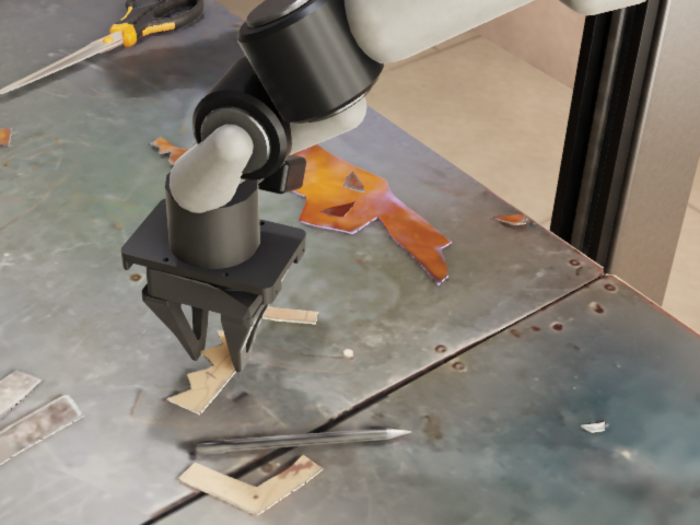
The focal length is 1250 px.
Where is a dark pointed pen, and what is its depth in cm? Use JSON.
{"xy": [219, 444], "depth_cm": 80.7}
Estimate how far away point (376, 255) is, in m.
0.98
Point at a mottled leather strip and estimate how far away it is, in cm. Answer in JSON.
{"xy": [69, 410], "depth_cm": 83.5}
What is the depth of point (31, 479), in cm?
79.1
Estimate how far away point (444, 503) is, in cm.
78.7
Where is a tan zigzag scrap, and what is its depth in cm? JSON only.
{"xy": [200, 395], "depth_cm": 81.8}
